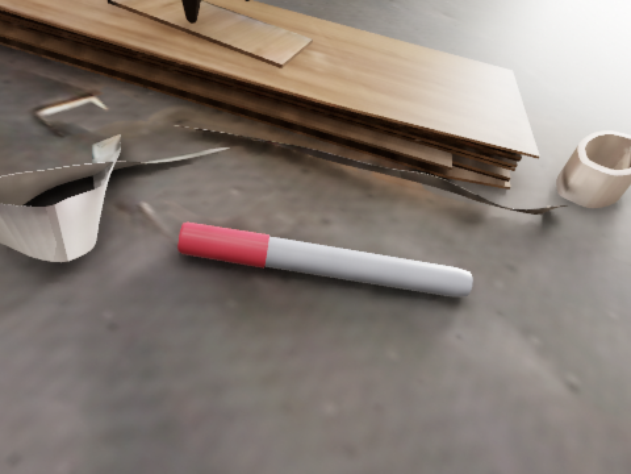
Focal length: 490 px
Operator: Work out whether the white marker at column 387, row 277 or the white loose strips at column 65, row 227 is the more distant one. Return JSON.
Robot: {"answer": "white marker"}
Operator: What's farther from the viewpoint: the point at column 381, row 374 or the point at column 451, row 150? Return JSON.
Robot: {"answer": "point at column 451, row 150"}
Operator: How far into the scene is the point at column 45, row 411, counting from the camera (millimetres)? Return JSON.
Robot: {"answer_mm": 173}
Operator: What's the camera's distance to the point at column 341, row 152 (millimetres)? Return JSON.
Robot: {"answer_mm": 344}
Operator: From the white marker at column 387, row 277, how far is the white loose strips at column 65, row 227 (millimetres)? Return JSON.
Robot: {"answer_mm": 151}
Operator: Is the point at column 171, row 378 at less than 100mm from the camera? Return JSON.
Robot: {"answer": false}
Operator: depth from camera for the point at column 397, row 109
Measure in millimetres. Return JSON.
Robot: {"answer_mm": 334}
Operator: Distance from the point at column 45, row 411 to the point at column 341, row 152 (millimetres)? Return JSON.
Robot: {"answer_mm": 240}
